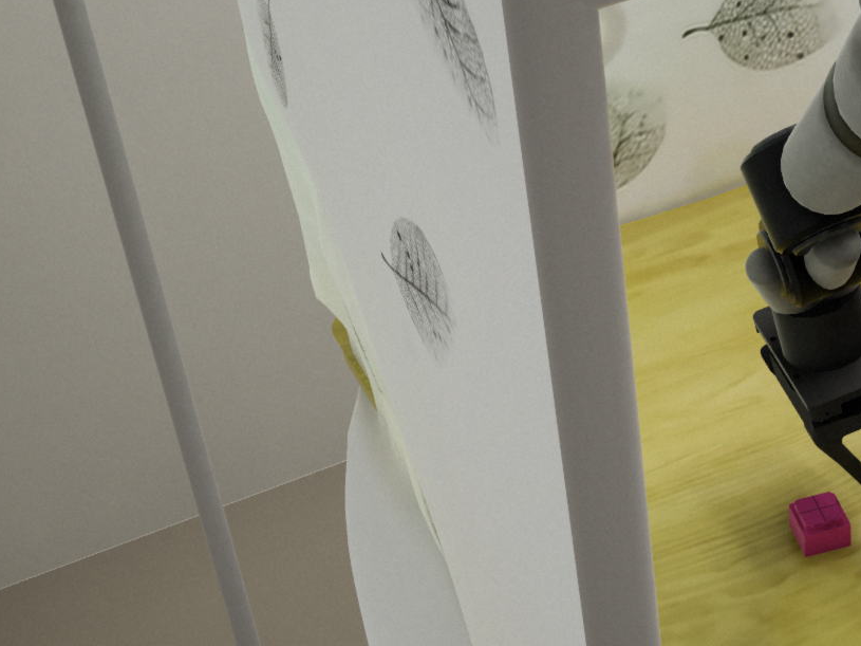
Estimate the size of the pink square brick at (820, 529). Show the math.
True span ≈ 3.7 cm
Endpoints: (812, 495), (826, 551)
Span in the image = √((826 - 812)² + (551 - 495)²) = 58 px
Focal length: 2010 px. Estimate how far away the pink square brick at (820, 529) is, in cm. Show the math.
Depth = focal length · true span / span in the image = 2010 · 3.7 / 58 = 128.2 cm
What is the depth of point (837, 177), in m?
1.008
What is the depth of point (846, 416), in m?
1.229
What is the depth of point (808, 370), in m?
1.234
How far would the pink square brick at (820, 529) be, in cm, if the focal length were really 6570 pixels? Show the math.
Depth = focal length · true span / span in the image = 6570 · 3.7 / 58 = 419.1 cm
